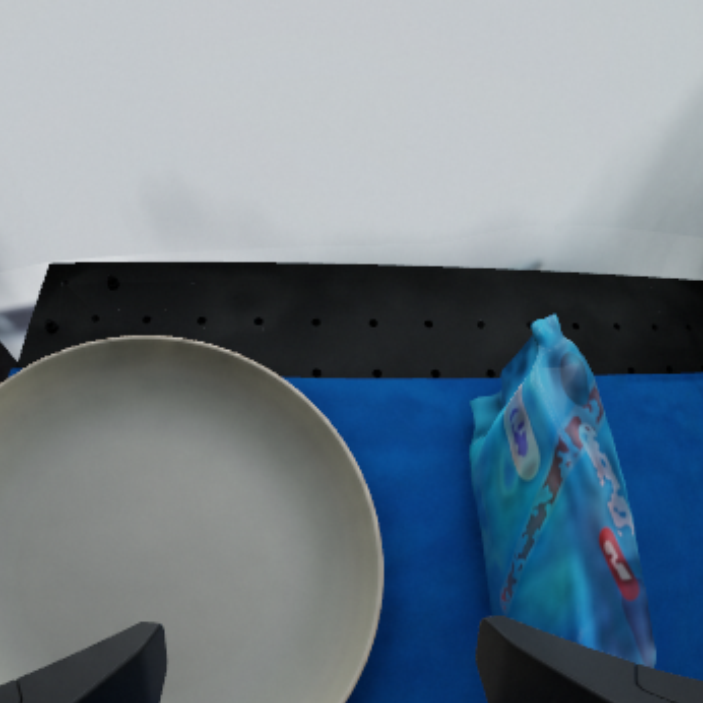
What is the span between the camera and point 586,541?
0.520 ft

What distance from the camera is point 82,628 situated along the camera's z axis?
18.7 cm

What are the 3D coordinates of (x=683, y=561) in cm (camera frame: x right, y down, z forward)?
(17.0, 10.7, 22.8)

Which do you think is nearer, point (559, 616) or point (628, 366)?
point (559, 616)

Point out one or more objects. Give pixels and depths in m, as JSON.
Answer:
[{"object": "blue packet", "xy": [557, 488], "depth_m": 0.173}]

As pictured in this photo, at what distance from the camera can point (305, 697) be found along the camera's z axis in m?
0.178

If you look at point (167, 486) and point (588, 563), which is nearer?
point (588, 563)

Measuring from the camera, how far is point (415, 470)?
0.244m

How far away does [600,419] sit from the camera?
0.186 metres

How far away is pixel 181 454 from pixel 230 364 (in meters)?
0.047

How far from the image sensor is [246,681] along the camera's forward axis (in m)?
0.186

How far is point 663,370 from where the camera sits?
290 mm

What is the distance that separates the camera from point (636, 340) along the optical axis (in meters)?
0.299

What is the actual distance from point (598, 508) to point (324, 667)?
0.115m

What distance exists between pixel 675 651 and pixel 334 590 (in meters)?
0.171

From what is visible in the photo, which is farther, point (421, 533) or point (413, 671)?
point (421, 533)

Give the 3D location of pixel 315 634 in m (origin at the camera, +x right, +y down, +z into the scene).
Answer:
(-0.012, 0.113, 0.196)

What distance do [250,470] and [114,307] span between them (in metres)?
0.120
